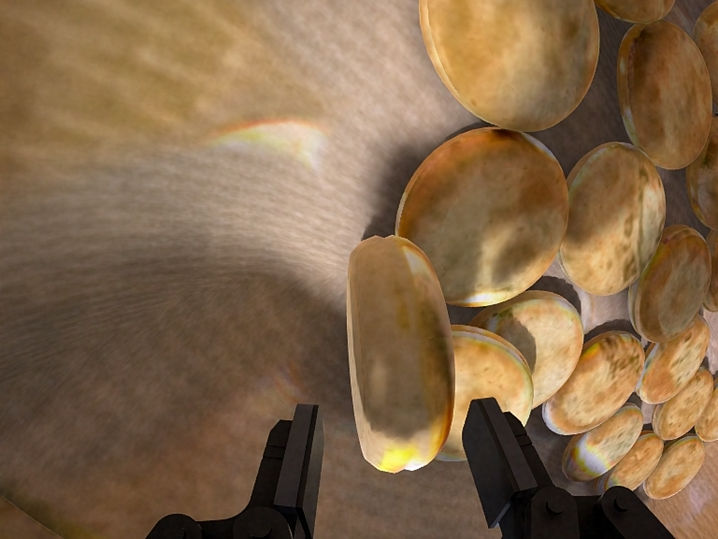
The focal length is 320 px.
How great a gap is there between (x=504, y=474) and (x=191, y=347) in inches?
4.93

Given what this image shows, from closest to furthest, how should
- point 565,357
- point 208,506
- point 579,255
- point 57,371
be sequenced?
point 57,371 → point 208,506 → point 579,255 → point 565,357

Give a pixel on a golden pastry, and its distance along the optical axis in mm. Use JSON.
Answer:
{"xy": [385, 291], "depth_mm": 90}

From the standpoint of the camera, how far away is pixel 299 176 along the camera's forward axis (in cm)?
12.4

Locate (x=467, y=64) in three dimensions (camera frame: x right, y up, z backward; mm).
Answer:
(38, 71, -91)

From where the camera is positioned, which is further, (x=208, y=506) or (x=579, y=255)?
(x=579, y=255)

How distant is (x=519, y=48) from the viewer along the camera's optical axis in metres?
0.09

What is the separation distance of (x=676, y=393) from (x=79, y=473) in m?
0.43

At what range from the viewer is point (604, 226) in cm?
14.0

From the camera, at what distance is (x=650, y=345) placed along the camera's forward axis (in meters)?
0.19

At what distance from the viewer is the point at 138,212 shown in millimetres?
84

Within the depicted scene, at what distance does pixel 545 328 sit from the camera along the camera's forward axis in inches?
6.46

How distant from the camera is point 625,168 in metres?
0.13

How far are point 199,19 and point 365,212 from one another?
4.10 inches

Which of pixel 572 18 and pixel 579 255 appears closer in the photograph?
pixel 572 18

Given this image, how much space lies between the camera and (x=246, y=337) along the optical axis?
149 mm

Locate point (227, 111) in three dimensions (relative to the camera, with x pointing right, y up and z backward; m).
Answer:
(-0.043, 0.052, -0.091)

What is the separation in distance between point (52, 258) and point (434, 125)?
0.487 feet
